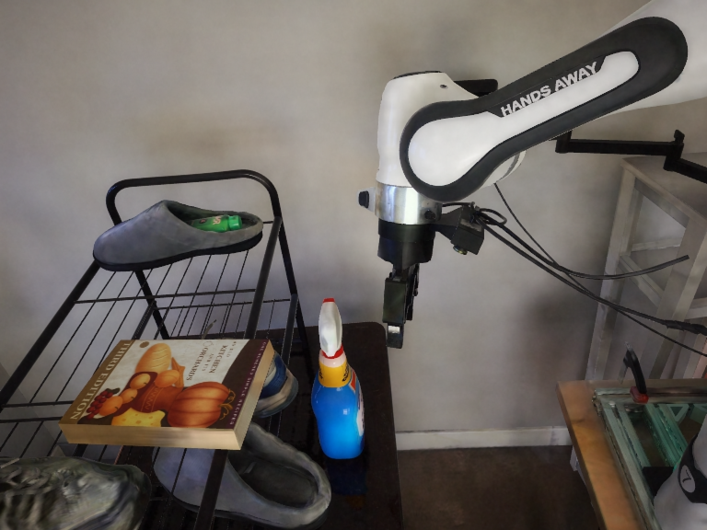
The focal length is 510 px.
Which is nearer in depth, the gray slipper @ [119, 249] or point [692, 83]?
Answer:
point [692, 83]
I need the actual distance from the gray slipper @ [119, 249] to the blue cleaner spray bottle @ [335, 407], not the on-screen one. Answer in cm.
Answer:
40.9
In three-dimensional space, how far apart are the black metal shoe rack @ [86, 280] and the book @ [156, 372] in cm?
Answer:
29.7
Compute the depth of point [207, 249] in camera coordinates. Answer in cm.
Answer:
80.4
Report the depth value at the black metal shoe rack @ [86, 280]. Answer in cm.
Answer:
78.6
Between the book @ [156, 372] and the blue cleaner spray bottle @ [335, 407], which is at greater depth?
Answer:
blue cleaner spray bottle
